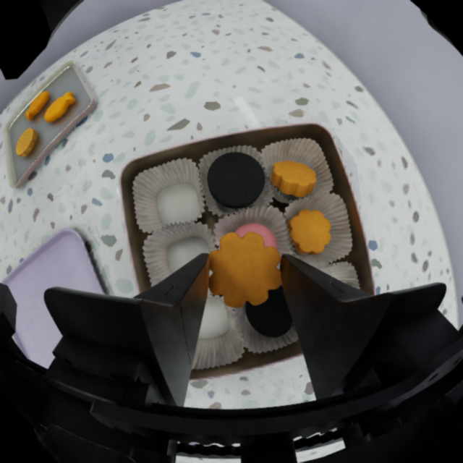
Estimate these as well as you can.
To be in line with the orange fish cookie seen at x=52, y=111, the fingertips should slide 0.263 m to the left.
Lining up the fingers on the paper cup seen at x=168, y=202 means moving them 0.065 m to the left and 0.010 m up.
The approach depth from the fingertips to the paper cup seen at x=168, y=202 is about 0.098 m.
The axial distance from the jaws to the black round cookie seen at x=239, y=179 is 0.069 m.
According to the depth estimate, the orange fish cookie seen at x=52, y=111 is 0.193 m from the camera.
